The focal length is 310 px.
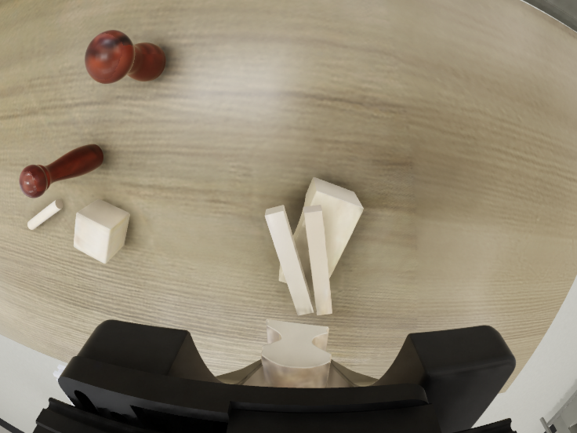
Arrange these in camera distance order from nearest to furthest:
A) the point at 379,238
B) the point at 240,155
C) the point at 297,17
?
the point at 297,17
the point at 240,155
the point at 379,238

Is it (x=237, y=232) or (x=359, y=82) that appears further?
(x=237, y=232)

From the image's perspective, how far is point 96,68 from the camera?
11.4cm

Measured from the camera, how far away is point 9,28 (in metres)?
0.143

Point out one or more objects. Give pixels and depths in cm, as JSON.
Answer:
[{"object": "light wooden cube", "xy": [104, 239], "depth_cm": 17.8}, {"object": "wooden stick", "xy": [319, 271], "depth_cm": 17.1}, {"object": "light wooden dowel", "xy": [40, 220], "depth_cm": 19.8}]

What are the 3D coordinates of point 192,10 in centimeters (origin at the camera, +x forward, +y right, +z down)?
(15.2, -5.8, -12.4)

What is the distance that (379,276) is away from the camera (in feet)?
0.718

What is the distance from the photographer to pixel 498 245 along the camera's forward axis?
0.685ft

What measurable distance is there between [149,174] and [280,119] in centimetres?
9.4

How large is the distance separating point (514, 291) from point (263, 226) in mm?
234

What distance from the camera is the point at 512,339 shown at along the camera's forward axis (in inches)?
9.92

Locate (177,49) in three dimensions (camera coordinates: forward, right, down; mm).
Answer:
(161, -67, -101)

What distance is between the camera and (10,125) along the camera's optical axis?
0.574 ft

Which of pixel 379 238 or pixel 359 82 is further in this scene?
pixel 379 238

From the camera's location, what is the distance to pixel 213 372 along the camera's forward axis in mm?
265

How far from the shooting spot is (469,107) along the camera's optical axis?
6.70 inches

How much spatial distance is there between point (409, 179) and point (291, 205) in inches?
3.12

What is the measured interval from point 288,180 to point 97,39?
13.6cm
